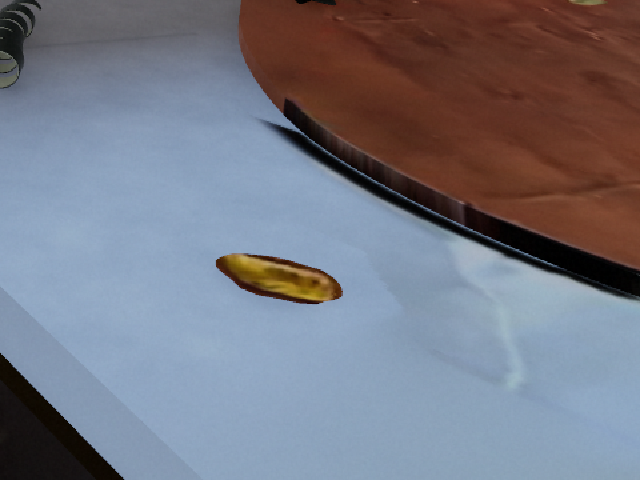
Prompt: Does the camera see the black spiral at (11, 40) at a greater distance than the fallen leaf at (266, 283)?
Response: Yes

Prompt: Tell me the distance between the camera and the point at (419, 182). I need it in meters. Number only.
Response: 0.463

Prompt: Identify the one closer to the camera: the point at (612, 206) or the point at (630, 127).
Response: point at (612, 206)

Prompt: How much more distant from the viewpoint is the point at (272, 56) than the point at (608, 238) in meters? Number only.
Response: 0.111

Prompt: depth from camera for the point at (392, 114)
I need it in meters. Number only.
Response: 0.516

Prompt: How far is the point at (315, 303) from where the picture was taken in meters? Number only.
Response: 0.392

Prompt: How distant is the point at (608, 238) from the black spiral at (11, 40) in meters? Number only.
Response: 0.222

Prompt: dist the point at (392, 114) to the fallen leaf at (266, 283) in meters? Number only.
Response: 0.137

